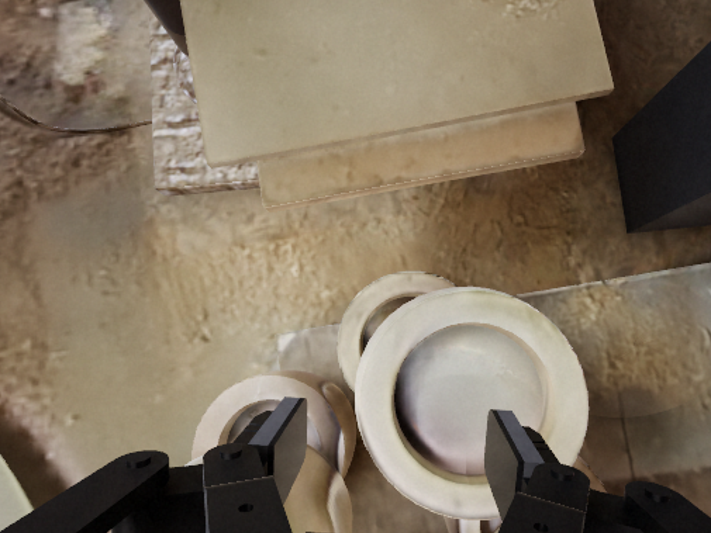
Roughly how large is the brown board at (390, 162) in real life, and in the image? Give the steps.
True size ~ 25.3 cm
Edge pixels: (260, 186), (581, 128)
Apparent size = sqrt((581 - 260)**2 + (186 - 128)**2) = 326 px
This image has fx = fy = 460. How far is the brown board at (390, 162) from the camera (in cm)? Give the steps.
Distance from the camera = focal length * true size / apparent size = 460 * 25.3 / 326 = 35.7 cm
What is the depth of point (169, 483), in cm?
10.2
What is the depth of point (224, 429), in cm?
38.0
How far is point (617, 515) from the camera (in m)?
0.098
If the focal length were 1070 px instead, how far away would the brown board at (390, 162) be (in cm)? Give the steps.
Distance from the camera = focal length * true size / apparent size = 1070 * 25.3 / 326 = 83.0 cm
